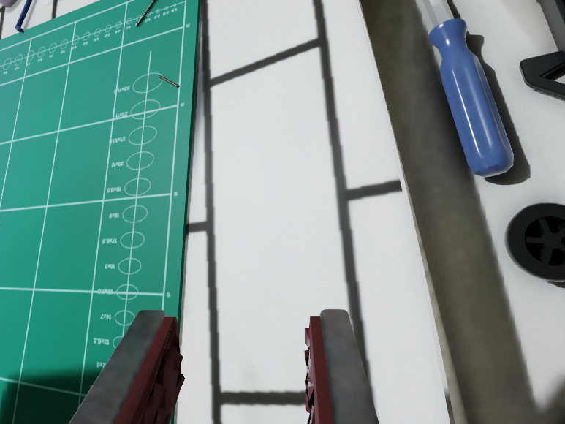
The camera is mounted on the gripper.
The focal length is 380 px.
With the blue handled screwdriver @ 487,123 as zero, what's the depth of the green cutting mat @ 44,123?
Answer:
Compared with the blue handled screwdriver @ 487,123, the green cutting mat @ 44,123 is farther from the lens by 5.2 inches.
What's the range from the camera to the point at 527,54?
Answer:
The camera is separated from the point at 527,54 by 5.4 inches.
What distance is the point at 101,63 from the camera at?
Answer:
Relative to the camera, the point at 101,63 sits at a depth of 9.6 inches.
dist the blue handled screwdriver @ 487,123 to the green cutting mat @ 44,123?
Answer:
The direct distance between the blue handled screwdriver @ 487,123 and the green cutting mat @ 44,123 works out to 10.7 inches.
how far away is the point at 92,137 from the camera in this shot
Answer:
The point at 92,137 appears at a camera distance of 9.3 inches.
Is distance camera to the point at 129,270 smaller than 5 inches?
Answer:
no
